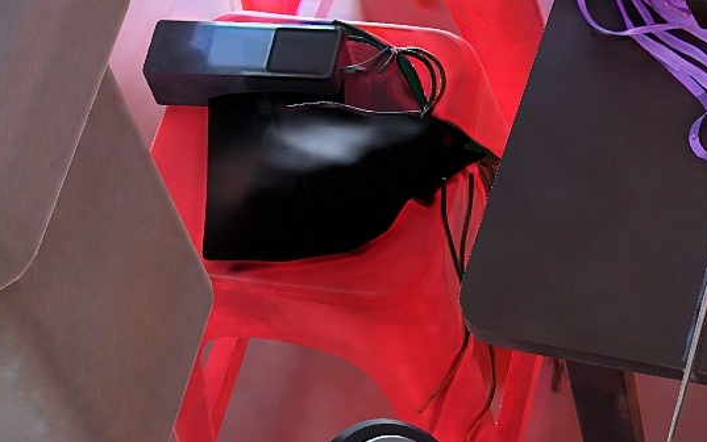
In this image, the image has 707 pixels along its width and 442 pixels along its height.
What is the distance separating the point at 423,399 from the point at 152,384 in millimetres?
630

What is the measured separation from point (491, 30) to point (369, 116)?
0.289 metres

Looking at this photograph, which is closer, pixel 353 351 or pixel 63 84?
pixel 63 84

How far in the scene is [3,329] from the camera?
3.303 ft

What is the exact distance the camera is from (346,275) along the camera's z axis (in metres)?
1.684

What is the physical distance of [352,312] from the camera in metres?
1.692

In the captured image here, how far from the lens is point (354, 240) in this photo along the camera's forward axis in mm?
1669

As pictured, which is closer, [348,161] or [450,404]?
[348,161]

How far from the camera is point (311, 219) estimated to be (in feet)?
5.428

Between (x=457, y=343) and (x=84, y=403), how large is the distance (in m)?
0.708

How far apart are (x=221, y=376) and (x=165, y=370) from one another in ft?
2.814

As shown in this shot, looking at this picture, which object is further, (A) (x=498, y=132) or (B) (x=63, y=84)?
(A) (x=498, y=132)

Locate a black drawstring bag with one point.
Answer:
(290, 163)

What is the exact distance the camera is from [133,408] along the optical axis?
1151 mm

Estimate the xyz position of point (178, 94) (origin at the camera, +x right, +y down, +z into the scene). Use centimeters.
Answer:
(-14.8, -10.8, 179.5)

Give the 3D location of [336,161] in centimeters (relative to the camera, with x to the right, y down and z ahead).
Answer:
(-1.3, -4.7, 166.3)

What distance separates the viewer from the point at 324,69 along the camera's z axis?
1742 millimetres

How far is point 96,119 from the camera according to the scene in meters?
1.063
